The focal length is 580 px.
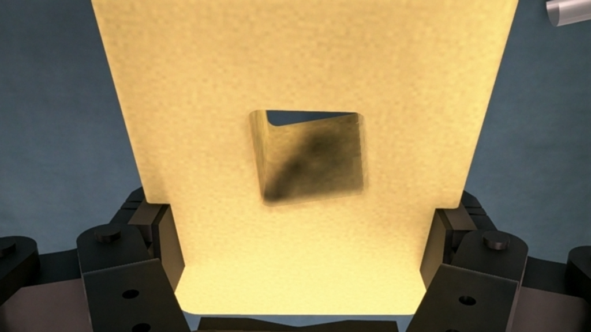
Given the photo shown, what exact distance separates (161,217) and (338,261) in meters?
0.05

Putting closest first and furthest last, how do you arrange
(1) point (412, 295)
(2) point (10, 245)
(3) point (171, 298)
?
1. (3) point (171, 298)
2. (2) point (10, 245)
3. (1) point (412, 295)

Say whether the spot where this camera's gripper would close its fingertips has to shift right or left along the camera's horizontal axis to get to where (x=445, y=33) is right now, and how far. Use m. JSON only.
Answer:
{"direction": "right", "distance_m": 0.023}

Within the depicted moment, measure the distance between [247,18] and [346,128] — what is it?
0.177 ft

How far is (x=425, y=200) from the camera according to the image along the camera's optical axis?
0.13 meters

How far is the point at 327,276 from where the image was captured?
0.487ft

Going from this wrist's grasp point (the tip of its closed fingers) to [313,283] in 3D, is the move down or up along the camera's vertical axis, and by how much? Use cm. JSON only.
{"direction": "down", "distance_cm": 2.0}

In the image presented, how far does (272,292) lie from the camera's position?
15.5cm

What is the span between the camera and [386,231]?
13.5 cm

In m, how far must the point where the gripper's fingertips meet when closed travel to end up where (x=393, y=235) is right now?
0.03

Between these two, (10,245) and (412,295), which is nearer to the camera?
(10,245)

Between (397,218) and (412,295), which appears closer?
(397,218)

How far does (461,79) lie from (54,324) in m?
0.09

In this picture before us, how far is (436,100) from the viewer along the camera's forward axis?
0.11m

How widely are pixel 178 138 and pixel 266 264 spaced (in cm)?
4.6

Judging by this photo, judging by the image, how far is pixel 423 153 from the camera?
116mm

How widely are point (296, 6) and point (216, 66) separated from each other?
0.74 inches

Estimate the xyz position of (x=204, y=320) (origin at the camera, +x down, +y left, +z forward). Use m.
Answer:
(0.024, 0.014, 0.091)

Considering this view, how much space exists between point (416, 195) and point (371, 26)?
0.144 feet

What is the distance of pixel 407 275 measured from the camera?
147 mm

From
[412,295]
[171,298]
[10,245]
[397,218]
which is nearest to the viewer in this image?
[171,298]

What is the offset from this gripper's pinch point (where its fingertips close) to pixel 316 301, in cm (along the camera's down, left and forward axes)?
(2.7, -0.4, 0.2)

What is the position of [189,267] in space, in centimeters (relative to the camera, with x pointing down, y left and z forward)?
(2.6, 2.7, 14.7)

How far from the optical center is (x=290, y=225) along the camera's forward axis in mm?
134

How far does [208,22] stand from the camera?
0.316ft

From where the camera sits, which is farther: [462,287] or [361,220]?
[361,220]

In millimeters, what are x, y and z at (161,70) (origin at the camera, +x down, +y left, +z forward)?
(-17, 24, 104)
